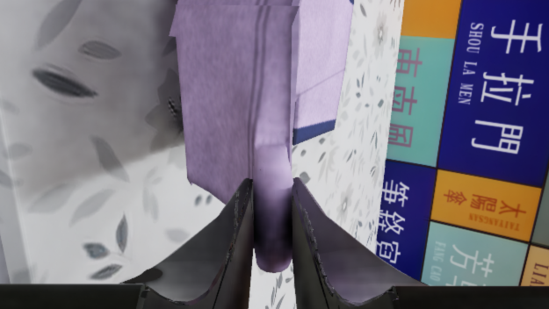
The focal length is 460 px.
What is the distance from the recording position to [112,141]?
0.251 m

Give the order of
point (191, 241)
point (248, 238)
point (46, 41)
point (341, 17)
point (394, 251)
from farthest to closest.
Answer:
point (394, 251) > point (341, 17) > point (46, 41) > point (248, 238) > point (191, 241)

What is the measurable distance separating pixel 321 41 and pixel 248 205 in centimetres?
37.5

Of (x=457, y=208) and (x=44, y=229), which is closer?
(x=44, y=229)

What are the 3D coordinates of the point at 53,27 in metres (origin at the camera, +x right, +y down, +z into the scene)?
(-0.101, -0.058, 0.206)

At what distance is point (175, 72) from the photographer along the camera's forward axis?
0.286 metres

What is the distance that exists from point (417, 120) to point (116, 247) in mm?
661

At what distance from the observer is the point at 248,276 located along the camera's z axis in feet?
0.429

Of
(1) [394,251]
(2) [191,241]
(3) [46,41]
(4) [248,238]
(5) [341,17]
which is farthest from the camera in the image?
(1) [394,251]

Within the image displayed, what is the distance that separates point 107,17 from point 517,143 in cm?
71.6

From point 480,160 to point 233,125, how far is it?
0.719 meters

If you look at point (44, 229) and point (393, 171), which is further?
point (393, 171)

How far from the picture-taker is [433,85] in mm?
788

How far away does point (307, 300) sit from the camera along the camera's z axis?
101mm

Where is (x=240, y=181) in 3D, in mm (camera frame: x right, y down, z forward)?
(-13, 10, 176)

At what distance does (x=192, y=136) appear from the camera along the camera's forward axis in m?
0.210

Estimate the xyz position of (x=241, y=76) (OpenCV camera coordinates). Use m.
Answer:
(-0.012, -0.028, 0.165)

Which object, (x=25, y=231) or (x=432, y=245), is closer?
(x=25, y=231)

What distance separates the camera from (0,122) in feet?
0.637

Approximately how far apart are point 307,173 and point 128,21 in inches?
12.25

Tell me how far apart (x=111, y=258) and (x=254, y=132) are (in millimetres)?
162

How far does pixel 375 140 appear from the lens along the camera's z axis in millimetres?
766

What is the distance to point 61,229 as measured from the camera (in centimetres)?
23.2
